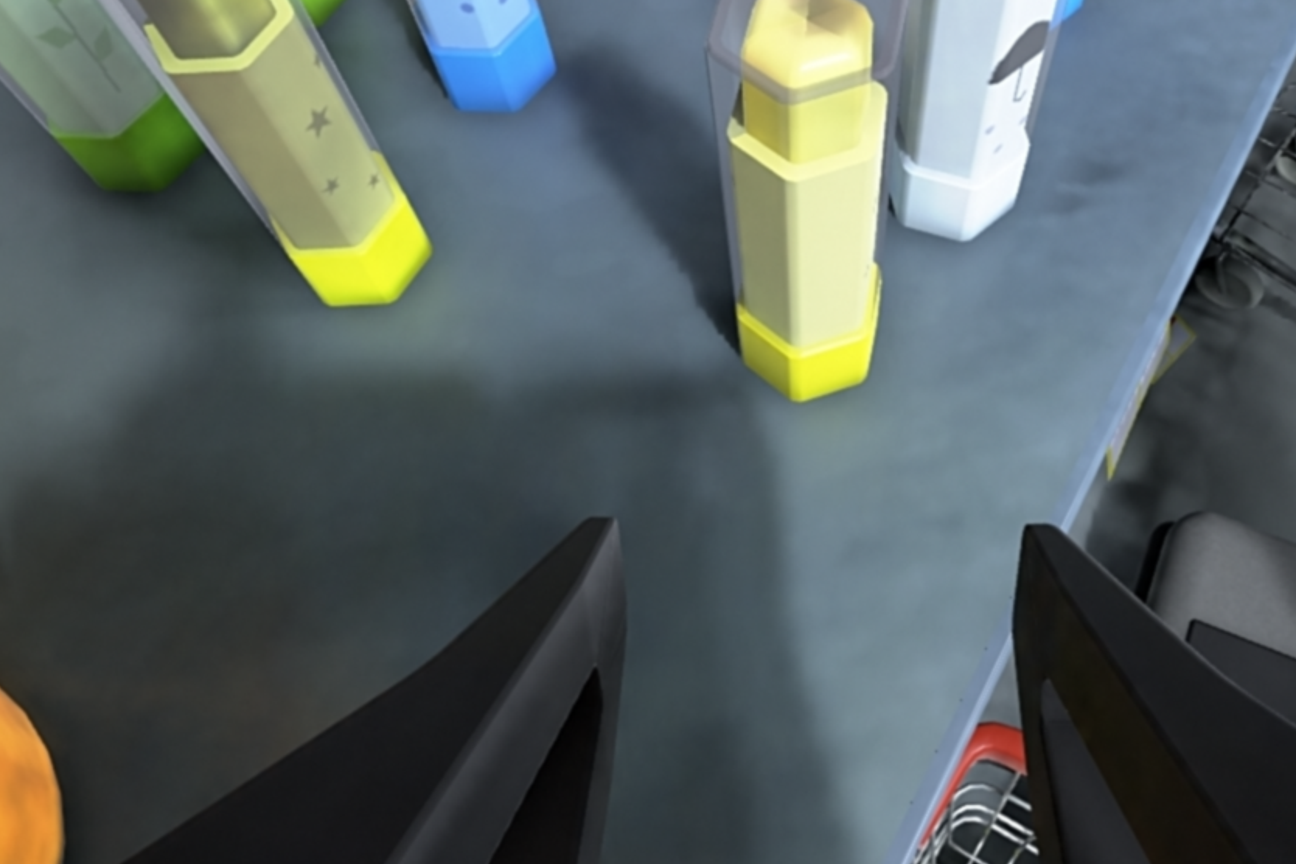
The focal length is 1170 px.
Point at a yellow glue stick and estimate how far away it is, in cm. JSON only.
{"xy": [230, 24], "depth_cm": 14.4}
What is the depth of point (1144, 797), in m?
0.075
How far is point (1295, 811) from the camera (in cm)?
6.4
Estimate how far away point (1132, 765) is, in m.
0.077
